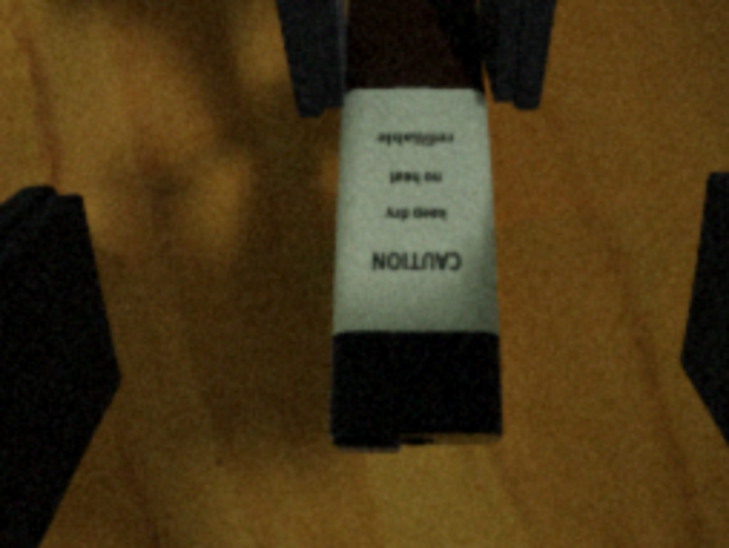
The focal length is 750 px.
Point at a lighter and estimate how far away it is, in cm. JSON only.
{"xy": [417, 84], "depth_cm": 11.9}
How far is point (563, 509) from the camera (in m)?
0.233
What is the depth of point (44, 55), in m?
0.303
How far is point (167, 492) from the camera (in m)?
0.279
